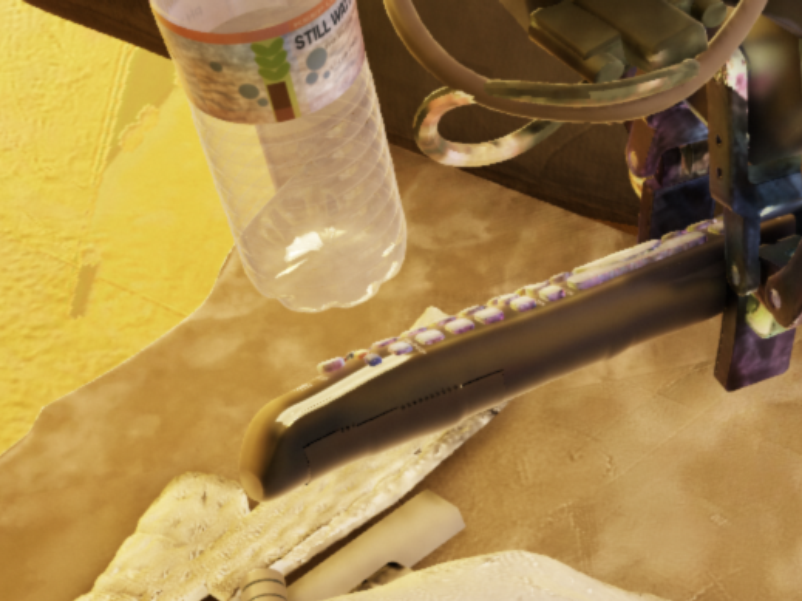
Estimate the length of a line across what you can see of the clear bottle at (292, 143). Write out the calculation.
Real size ≈ 6.1 cm
Edge pixels: (207, 163), (382, 123)
Size in pixels = √((382 - 207)² + (163 - 123)²) = 180 px
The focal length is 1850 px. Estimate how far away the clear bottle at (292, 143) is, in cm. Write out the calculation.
Depth = focal length · real size / size in pixels = 1850 · 6.1 / 180 = 62.7 cm
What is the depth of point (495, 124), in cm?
70.6
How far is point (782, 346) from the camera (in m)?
0.515
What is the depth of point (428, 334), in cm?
47.2
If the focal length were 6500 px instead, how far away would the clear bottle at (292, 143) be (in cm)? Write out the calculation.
Depth = focal length · real size / size in pixels = 6500 · 6.1 / 180 = 220.3 cm
